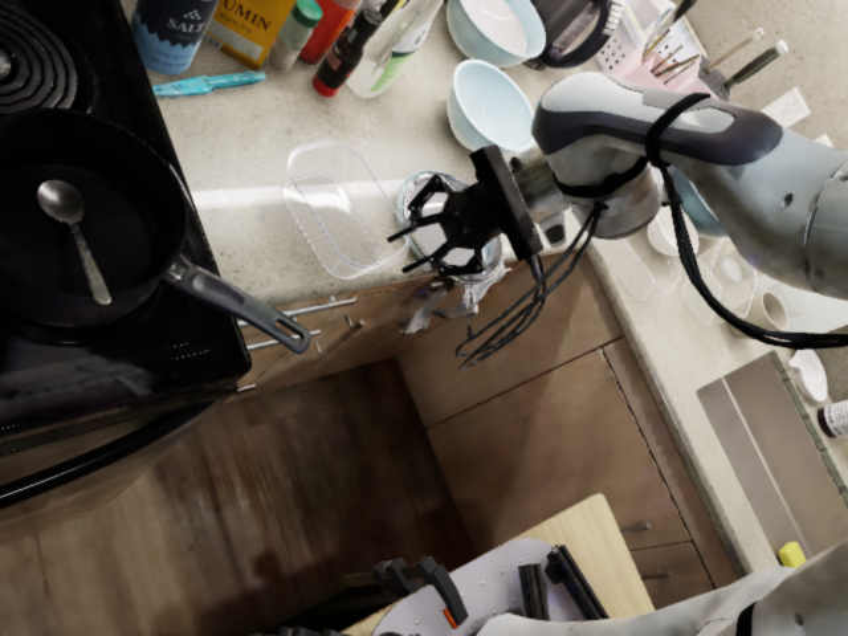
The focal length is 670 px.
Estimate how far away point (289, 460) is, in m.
1.699
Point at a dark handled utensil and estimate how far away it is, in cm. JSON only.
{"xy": [778, 52], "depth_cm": 128.2}
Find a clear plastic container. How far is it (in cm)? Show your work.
Pixel: (341, 190)
Opposite edges: (301, 144), (379, 271)
Apparent span = sqrt((379 - 301)^2 + (271 - 144)^2) = 149 px
Real span ≈ 20.0 cm
Depth = focal length * real span / apparent span = 670 * 20.0 / 149 = 89.9 cm
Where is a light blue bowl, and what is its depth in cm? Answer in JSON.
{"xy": [459, 31], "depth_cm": 122.7}
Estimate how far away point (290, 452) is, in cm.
170.9
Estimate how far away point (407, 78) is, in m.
1.172
